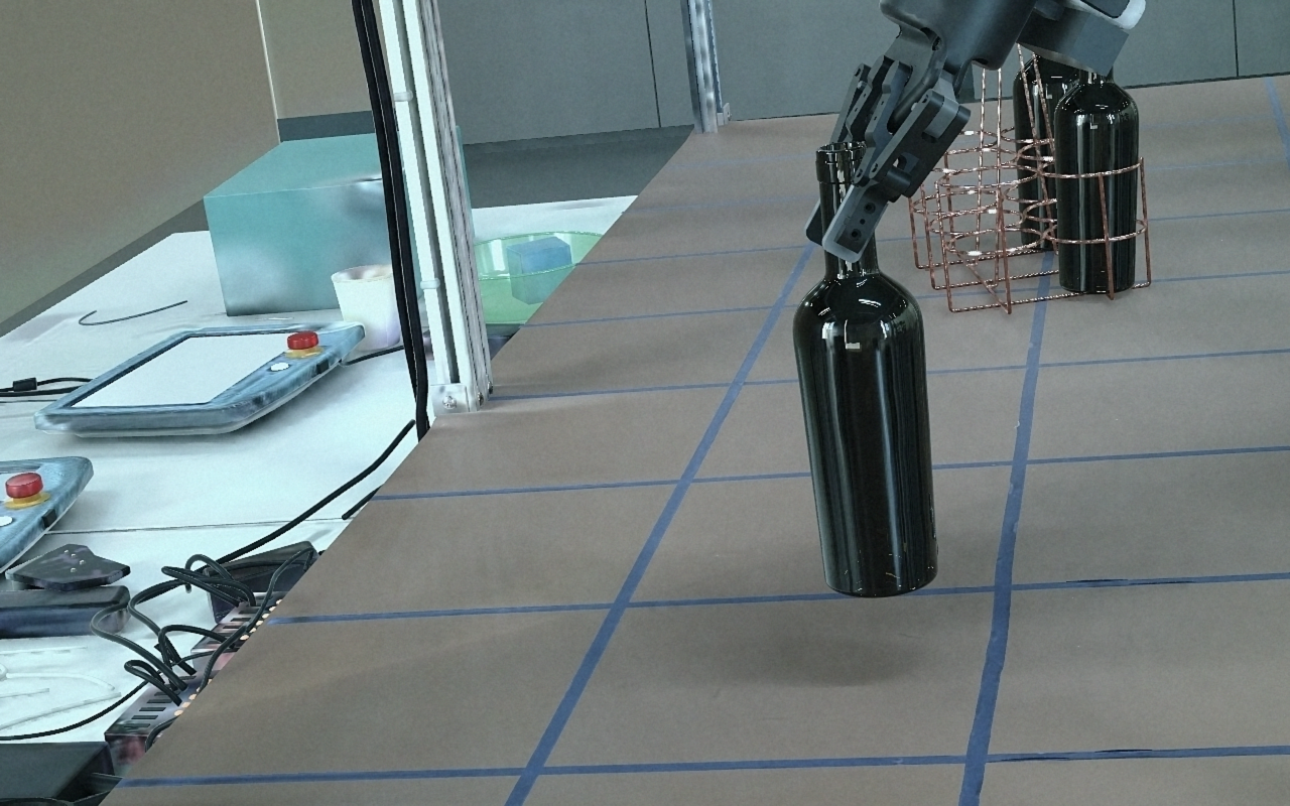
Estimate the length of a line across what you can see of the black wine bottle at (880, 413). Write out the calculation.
True size ≈ 6.9 cm
Edge pixels: (804, 424), (929, 407)
Size in pixels = √((929 − 804)² + (424 − 407)²) = 126 px
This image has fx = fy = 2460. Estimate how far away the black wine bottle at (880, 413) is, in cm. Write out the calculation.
Distance from the camera = focal length × true size / size in pixels = 2460 × 6.9 / 126 = 134.7 cm
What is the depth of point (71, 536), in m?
2.108
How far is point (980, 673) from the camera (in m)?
1.382
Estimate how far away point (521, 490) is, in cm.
180.8
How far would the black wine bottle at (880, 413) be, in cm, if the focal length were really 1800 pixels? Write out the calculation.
Distance from the camera = focal length × true size / size in pixels = 1800 × 6.9 / 126 = 98.6 cm
